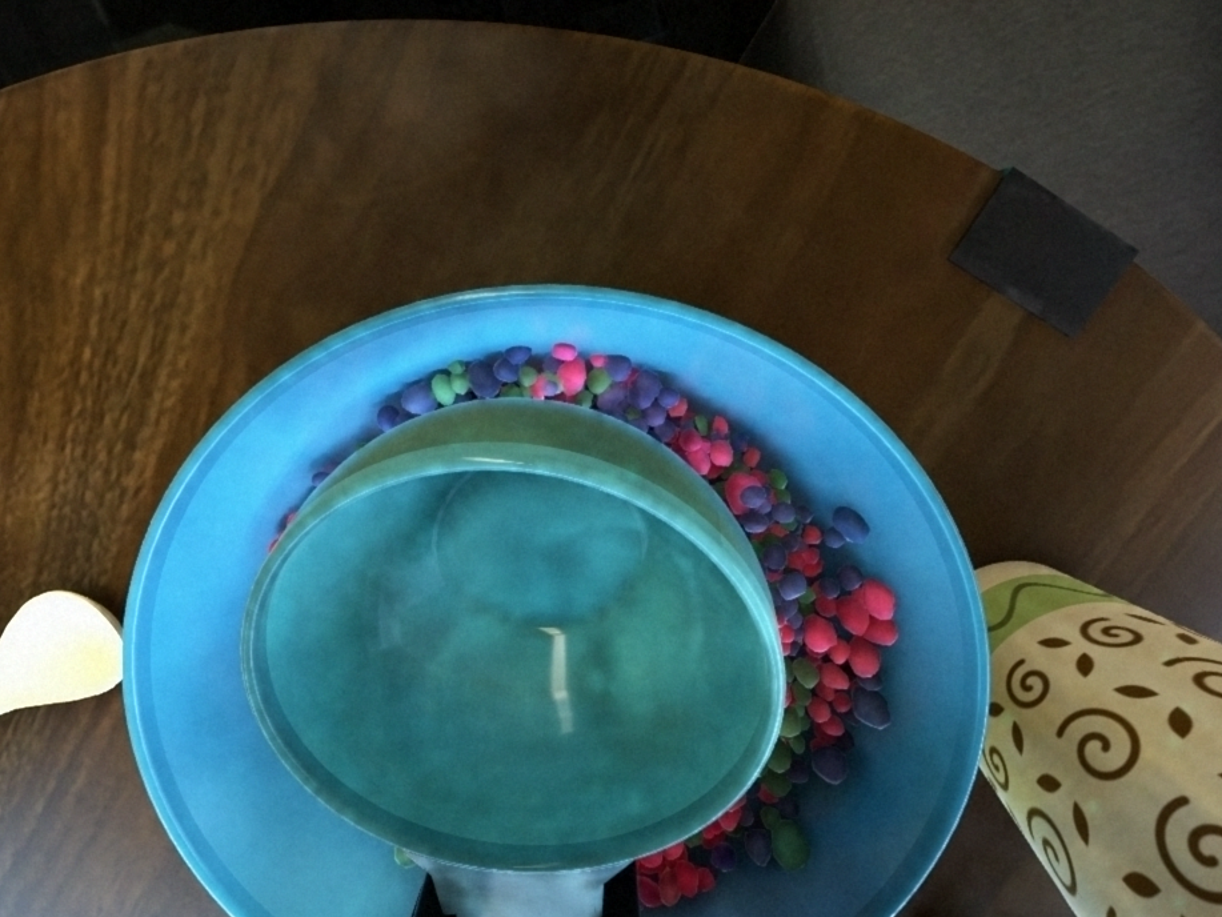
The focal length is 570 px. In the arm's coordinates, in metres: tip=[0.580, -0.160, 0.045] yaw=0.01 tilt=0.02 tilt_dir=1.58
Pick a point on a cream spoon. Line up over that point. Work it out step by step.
Cream spoon: at (51, 628)
Going straight down, the gripper lands at: (555, 674)
Gap right in the picture ≈ -0.169 m
Gap up in the picture ≈ -0.011 m (as if seen from straight overhead; perspective puts the point's pixel above the landing spot)
Picture right, in the arm's axes = (cos(yaw), sin(yaw)) = (cos(0.01), sin(0.01)) = (1.000, 0.010)
Picture up, in the arm's axes = (-sin(yaw), cos(yaw)) = (-0.010, 1.000)
Move = gap right · picture right + gap up · picture up = -0.169 · (1.000, 0.010) + (-0.011) · (-0.010, 1.000) = (-0.169, -0.013) m
Target = tip + move = (0.580, -0.160) + (-0.169, -0.013) = (0.411, -0.173) m
Length of the move = √((-0.169)² + (-0.013)²) = 0.169 m
Lined up before the move (within 0.02 m)? 0.169 ≥ 0.02, so no
